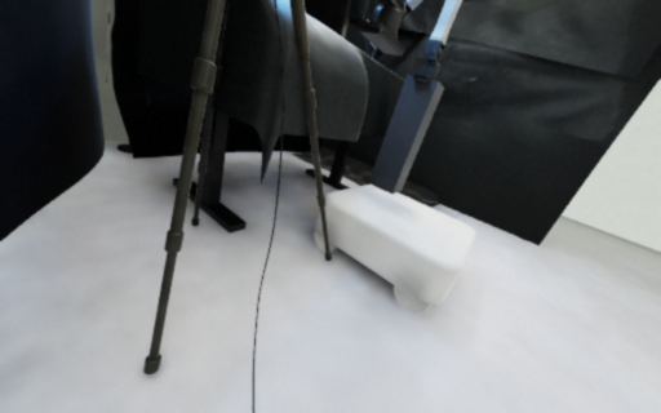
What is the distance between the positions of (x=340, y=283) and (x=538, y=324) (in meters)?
0.81

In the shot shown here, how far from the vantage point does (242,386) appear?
0.49 m

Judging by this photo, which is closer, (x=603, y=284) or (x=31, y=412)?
(x=31, y=412)

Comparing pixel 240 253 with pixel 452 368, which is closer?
pixel 452 368

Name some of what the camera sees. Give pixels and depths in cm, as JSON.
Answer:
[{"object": "light stand", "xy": [203, 72], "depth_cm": 38.9}]

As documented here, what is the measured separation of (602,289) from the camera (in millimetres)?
1445

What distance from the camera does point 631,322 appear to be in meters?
1.19

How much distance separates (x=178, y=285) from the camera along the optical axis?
0.67m

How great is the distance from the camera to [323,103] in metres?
0.66

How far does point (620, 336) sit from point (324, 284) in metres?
1.30

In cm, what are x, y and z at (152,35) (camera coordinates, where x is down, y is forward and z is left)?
(-55.9, 80.4, 58.0)

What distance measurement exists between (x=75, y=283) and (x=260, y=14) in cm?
75.1

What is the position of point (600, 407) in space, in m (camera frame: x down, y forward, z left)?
(0.562, 0.689, -0.757)

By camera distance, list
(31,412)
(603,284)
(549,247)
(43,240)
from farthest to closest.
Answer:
(549,247) > (603,284) > (43,240) > (31,412)

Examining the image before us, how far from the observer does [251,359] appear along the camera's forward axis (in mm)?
545

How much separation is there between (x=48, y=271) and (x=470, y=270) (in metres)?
1.51

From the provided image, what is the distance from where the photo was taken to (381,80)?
1.08 m

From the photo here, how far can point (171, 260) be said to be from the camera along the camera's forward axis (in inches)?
17.23
